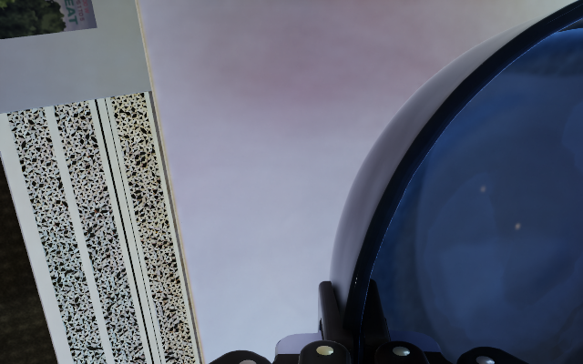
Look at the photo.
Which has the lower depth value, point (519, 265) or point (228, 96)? Point (519, 265)
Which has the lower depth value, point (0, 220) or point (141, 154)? Point (141, 154)
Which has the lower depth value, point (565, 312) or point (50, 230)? Point (565, 312)
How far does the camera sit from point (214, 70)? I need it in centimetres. Around 28.2 cm
